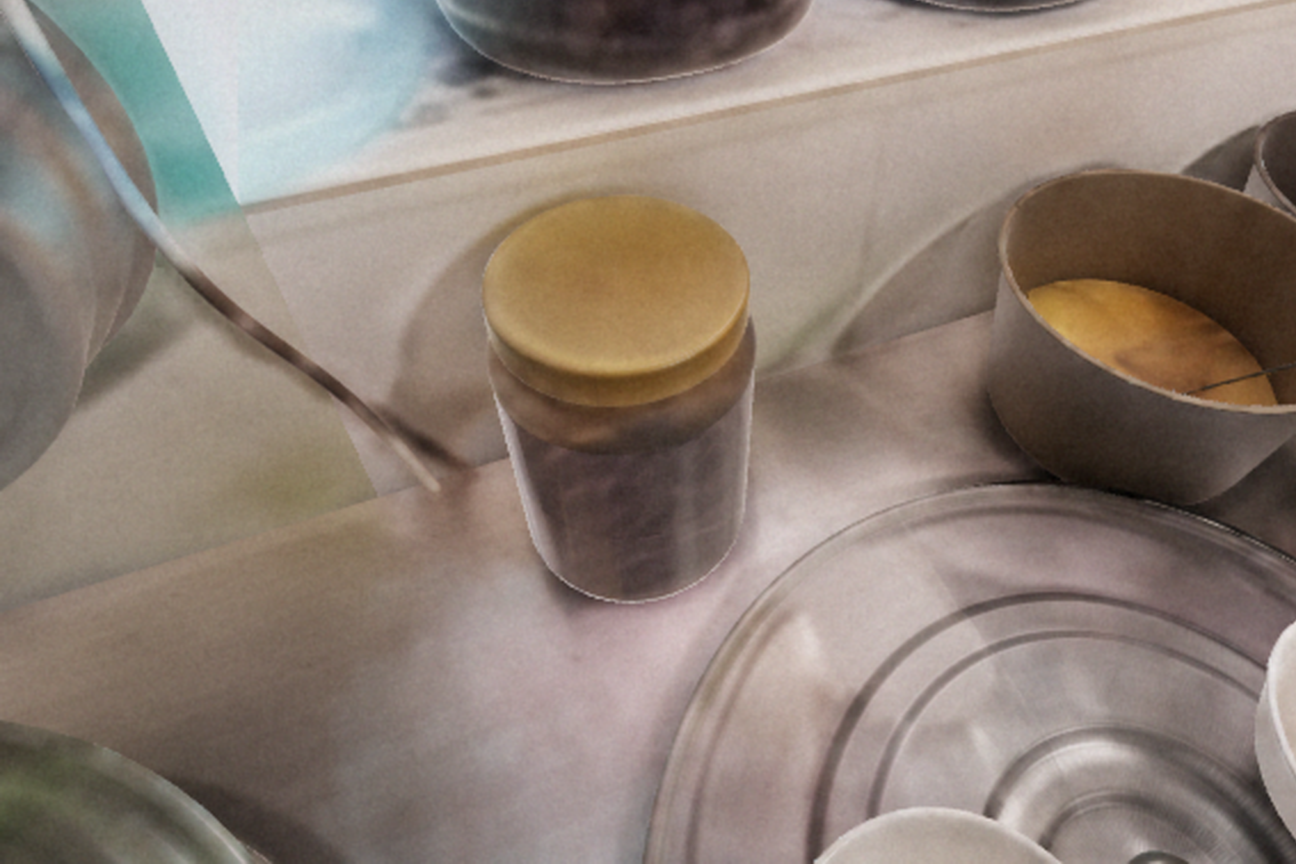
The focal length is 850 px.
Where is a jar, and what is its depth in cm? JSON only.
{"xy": [666, 405], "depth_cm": 33.7}
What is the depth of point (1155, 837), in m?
0.346
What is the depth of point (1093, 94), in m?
0.487
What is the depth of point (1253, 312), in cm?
52.4
